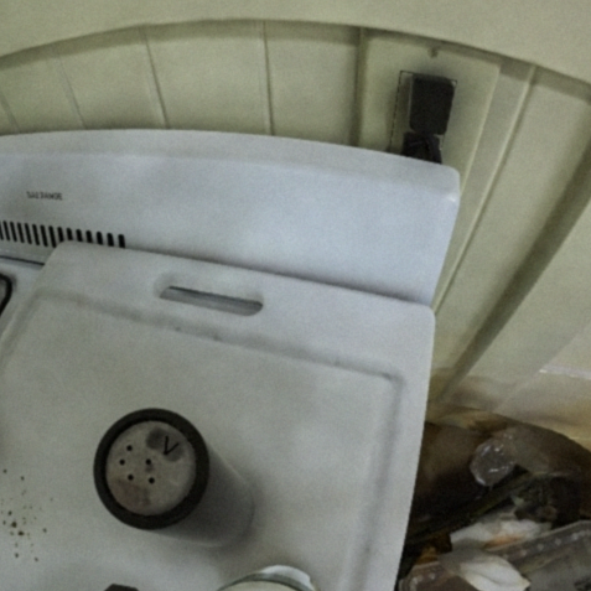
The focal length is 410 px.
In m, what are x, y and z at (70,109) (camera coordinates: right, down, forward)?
(-0.189, -0.159, 0.289)

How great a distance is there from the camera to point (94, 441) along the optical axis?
0.664 feet

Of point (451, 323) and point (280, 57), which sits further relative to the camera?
point (451, 323)

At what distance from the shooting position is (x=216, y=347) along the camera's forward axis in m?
0.24

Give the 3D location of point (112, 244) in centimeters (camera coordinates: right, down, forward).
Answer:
(-14.1, -4.1, 29.5)

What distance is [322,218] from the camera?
0.823ft

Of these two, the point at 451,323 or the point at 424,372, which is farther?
the point at 451,323

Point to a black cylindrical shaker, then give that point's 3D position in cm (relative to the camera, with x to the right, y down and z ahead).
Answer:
[150, 465], at (-4.3, 4.9, 10.9)

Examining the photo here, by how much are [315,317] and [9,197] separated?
0.943 ft

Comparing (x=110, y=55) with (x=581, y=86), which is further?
(x=110, y=55)

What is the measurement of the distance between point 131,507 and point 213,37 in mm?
260

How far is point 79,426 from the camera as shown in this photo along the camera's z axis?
20.7cm

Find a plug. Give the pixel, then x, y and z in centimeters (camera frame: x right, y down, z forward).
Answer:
(424, 115), at (7.3, -10.4, 21.4)

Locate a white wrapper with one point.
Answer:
(496,570)

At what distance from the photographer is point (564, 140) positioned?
0.23m

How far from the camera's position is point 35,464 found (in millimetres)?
193

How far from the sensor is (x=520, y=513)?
337mm

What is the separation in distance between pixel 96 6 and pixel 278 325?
0.776 feet

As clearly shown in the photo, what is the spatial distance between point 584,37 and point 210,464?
0.26m

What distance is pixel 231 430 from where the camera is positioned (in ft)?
0.68
